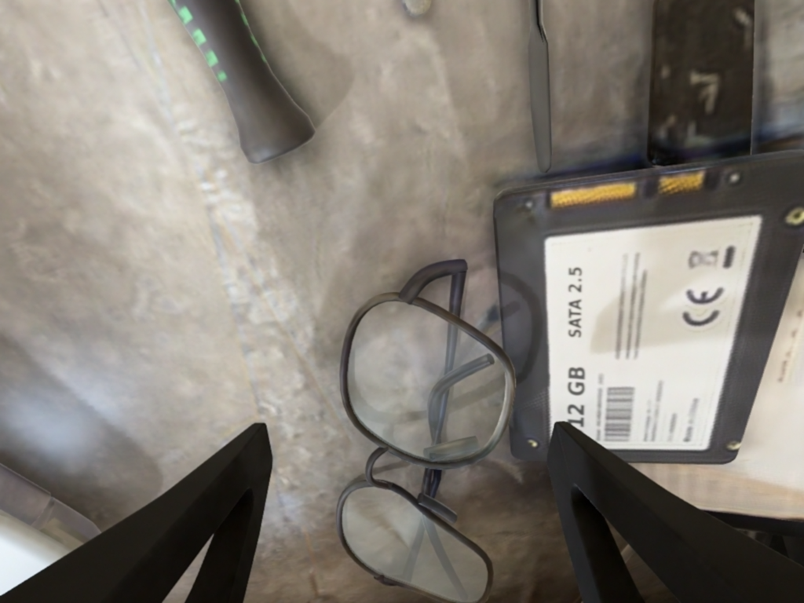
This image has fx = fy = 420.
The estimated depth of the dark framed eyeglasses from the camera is 12 cm.
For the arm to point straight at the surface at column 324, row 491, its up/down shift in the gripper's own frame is 4 cm down.
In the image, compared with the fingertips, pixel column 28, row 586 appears lower.
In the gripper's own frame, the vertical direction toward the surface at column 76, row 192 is up.
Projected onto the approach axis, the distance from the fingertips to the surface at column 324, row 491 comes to 2 cm.
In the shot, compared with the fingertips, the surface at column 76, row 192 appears higher.
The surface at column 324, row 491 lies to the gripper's left.
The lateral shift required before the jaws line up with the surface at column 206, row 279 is 5 cm to the left.
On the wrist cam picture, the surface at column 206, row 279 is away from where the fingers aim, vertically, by 4 cm up.
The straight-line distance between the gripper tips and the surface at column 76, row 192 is 9 cm.
